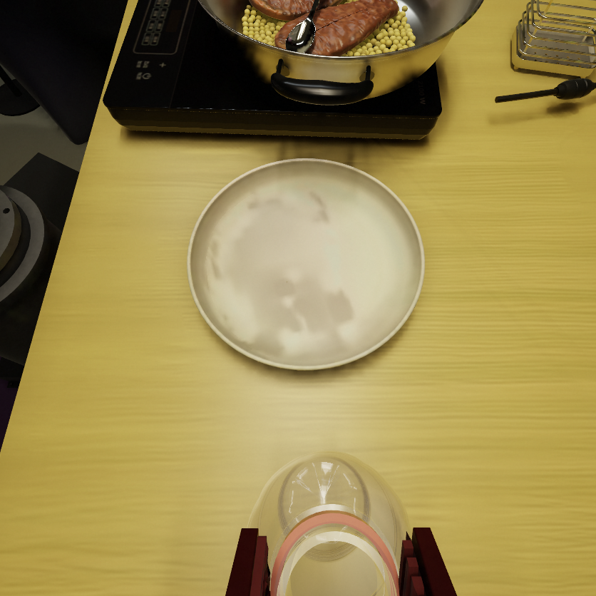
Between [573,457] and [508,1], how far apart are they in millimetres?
592

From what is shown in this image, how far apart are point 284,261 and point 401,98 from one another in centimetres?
20.8

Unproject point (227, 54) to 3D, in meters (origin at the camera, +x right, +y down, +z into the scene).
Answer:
(-0.078, -0.267, 0.418)

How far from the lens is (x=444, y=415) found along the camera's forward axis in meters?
0.32

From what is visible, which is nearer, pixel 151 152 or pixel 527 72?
pixel 151 152

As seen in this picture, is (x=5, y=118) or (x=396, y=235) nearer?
(x=396, y=235)

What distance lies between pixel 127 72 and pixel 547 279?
1.563 feet

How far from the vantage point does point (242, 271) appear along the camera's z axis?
37.2 centimetres

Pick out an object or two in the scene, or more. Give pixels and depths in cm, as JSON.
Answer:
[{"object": "silver wire basket", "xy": [584, 50], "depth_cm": 47.3}, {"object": "black power cord", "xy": [563, 91], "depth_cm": 41.4}, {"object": "white plate", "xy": [308, 261], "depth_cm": 37.4}]

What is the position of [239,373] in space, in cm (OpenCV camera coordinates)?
(-5.0, 6.5, 34.0)

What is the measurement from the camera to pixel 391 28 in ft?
1.37

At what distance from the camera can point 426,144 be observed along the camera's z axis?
431mm

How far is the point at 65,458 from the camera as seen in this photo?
318mm

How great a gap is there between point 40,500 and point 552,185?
0.55m

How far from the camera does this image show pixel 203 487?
308mm

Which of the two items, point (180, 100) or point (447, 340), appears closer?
point (447, 340)

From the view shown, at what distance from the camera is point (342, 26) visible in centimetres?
39.6

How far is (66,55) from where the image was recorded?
1245 mm
